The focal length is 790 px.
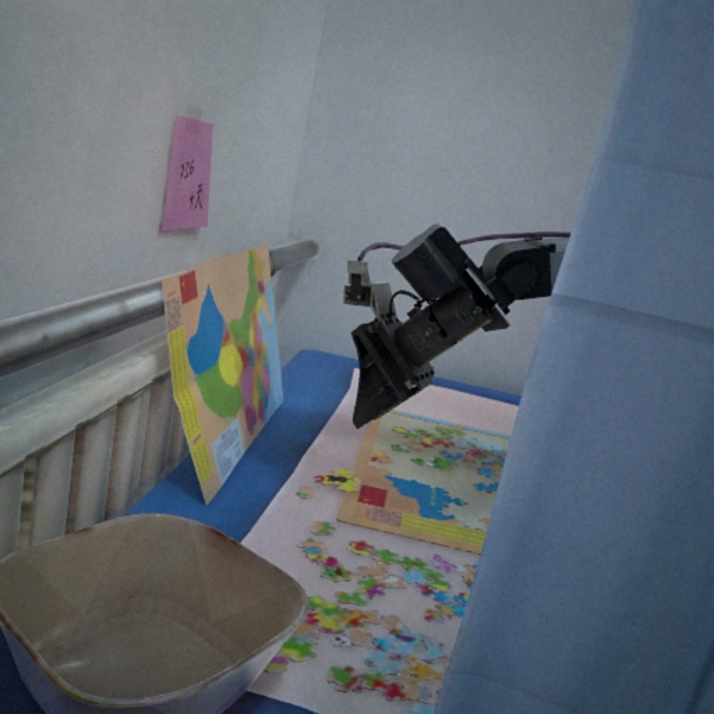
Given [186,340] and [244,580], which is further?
[186,340]

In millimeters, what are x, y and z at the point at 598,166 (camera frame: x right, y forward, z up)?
(103, 335, 81)

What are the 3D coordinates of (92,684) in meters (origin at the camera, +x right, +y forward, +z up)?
(-0.195, 0.581, -0.241)

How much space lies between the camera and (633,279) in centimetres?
34.6

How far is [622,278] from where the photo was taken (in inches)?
13.66

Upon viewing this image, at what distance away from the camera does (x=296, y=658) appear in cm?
65.5

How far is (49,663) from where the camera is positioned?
1.946 feet

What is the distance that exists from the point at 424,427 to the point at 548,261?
47.0 cm

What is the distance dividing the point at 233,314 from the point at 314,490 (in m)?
0.261

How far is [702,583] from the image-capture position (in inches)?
13.75

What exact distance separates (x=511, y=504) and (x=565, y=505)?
2.5 cm

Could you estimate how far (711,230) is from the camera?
1.091 feet

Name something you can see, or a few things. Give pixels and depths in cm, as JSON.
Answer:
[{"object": "metal pipe", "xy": [31, 332], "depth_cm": 60.2}, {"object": "map reference poster", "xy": [234, 359], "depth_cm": 104.5}, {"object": "puzzle board", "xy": [392, 498], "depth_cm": 99.2}, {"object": "radiator", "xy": [18, 437], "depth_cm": 61.9}]

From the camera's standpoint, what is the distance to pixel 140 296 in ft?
2.600

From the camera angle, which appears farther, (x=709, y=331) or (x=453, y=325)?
(x=453, y=325)

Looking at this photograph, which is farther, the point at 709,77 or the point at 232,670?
the point at 232,670

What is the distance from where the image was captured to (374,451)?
1133 mm

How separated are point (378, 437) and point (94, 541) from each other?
23.93 inches
